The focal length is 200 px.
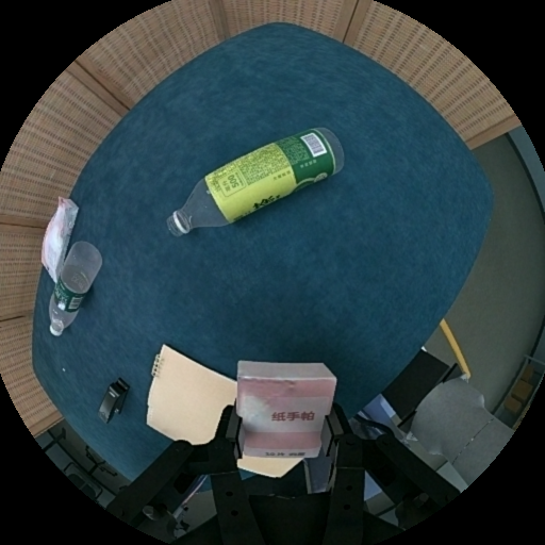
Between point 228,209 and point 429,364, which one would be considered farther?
point 429,364

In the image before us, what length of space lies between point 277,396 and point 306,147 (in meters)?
0.211

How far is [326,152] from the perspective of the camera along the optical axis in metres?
0.177

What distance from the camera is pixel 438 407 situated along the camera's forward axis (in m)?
0.212

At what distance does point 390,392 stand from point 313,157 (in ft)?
1.535

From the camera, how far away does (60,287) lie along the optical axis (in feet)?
0.615

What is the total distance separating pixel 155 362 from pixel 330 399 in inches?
10.31

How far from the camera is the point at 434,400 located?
226 millimetres

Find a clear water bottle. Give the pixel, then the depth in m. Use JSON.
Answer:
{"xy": [64, 292], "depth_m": 0.191}

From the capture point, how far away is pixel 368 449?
63mm

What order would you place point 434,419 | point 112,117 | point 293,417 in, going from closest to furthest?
point 293,417 → point 434,419 → point 112,117

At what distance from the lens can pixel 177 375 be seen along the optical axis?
0.809 ft

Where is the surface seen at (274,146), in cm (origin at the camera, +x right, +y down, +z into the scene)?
(0.2, -13.0, 17.8)

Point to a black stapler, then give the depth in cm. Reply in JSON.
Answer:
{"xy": [112, 396], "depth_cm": 21.9}

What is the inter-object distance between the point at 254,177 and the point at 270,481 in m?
0.654

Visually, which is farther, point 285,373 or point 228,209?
point 228,209

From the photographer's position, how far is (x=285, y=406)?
0.091 m

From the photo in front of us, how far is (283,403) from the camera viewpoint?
0.091 metres

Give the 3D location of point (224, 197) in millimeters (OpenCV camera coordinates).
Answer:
(-47, -73, 181)
